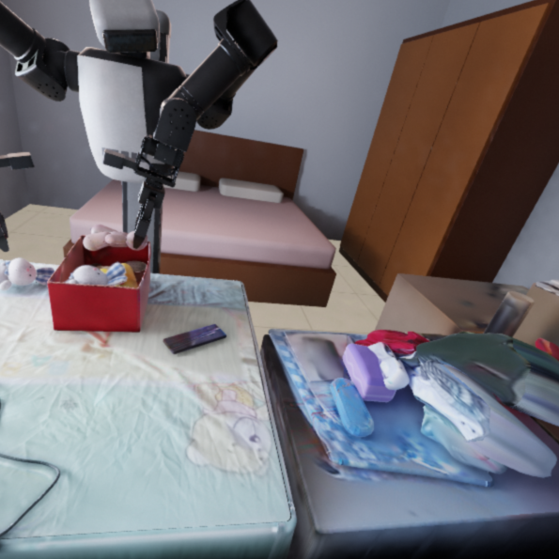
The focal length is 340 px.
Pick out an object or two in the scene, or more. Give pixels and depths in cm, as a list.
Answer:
- white plush rabbit [2, 280]: 80.8 cm
- blue glasses case [348, 408]: 69.5 cm
- purple container [352, 359]: 80.4 cm
- pink plush bear [91, 243]: 83.2 cm

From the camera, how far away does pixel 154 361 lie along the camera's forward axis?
72.2cm

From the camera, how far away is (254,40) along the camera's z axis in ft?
2.520

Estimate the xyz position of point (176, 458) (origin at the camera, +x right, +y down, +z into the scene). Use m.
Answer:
(-0.173, 0.295, 0.537)

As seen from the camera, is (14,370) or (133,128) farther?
(133,128)

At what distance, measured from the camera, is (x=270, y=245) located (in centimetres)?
239.4

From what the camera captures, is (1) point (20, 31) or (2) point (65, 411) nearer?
(2) point (65, 411)

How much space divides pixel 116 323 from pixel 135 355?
0.103 meters

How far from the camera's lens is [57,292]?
0.697 meters

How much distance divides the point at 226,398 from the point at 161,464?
0.596 ft

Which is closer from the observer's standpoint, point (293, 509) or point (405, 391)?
point (293, 509)

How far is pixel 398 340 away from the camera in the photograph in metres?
0.874

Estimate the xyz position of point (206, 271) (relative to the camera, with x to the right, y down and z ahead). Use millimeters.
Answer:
(-531, -50, 2343)

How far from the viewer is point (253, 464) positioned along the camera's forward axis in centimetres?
56.0

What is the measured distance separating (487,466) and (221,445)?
0.486 metres

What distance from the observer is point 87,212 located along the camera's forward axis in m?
2.186

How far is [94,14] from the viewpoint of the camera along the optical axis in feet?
2.564

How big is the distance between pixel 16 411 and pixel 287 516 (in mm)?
486
